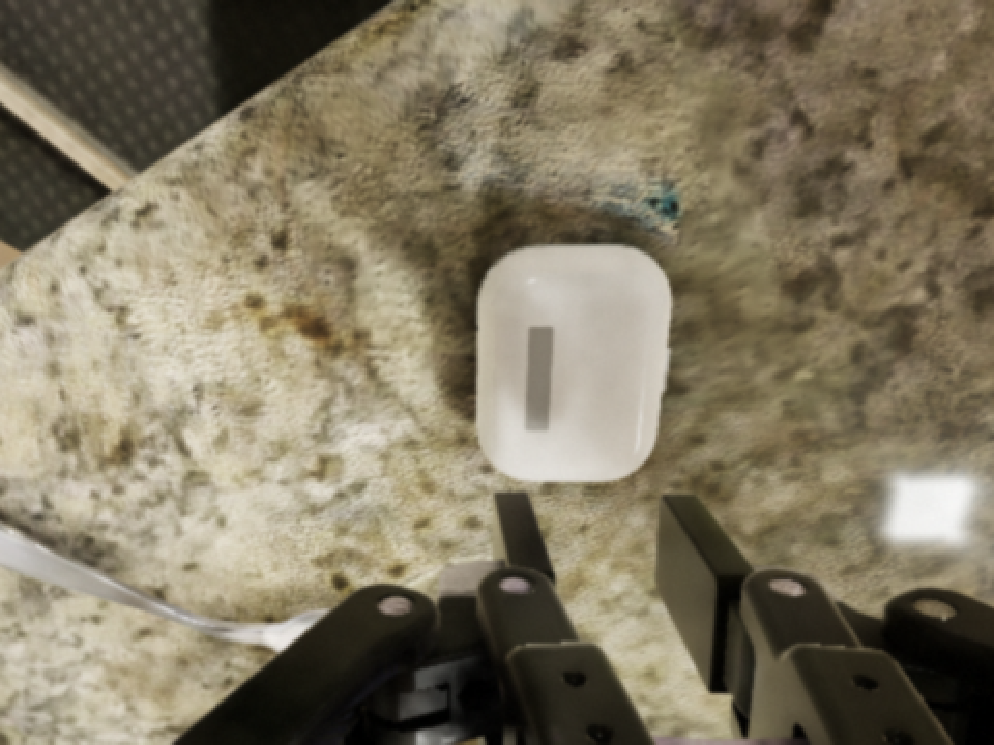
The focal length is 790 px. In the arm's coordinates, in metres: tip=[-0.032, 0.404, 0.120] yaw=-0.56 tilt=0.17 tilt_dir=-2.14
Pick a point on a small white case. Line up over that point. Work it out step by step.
Small white case: at (551, 359)
Spot straight below the gripper: (573, 464)
Offset right in the picture ≈ -0.007 m
Offset up in the picture ≈ 0.028 m
Picture right, in the arm's axes = (cos(yaw), sin(yaw)) = (cos(-0.56), sin(-0.56)) = (0.847, -0.531)
Picture up, in the arm's axes = (-sin(yaw), cos(yaw)) = (0.531, 0.847)
Move = offset right · picture right + offset up · picture up = -0.007 · (0.847, -0.531) + 0.028 · (0.531, 0.847) = (0.009, 0.027) m
Goal = tip + move = (-0.032, 0.404) + (0.009, 0.027) = (-0.023, 0.431) m
Distance to move = √(0.009² + 0.027²) = 0.028 m
Lined up before the move (within 0.02 m)? 0.028 ≥ 0.02, so no
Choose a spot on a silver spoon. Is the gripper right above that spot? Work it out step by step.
Silver spoon: at (13, 549)
Spot straight below the gripper: (573, 464)
Offset right in the picture ≈ -0.154 m
Offset up in the picture ≈ -0.034 m
Picture right, in the arm's axes = (cos(yaw), sin(yaw)) = (cos(-0.56), sin(-0.56)) = (0.847, -0.531)
Picture up, in the arm's axes = (-sin(yaw), cos(yaw)) = (0.531, 0.847)
Move = offset right · picture right + offset up · picture up = -0.154 · (0.847, -0.531) + (-0.034) · (0.531, 0.847) = (-0.148, 0.053) m
Goal = tip + move = (-0.032, 0.404) + (-0.148, 0.053) = (-0.180, 0.457) m
Distance to move = √((-0.148)² + 0.053²) = 0.157 m
Lined up (within 0.02 m)? 0.157 ≥ 0.02, so no
